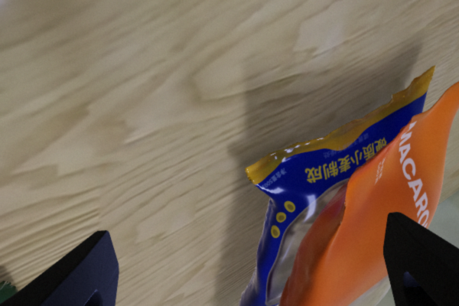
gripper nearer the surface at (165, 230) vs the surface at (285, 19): surface at (285, 19)
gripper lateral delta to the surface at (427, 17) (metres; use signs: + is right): 0.142
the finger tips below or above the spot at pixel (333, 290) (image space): above
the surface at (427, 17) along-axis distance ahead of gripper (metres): 0.255
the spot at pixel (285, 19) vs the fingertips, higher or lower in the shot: higher
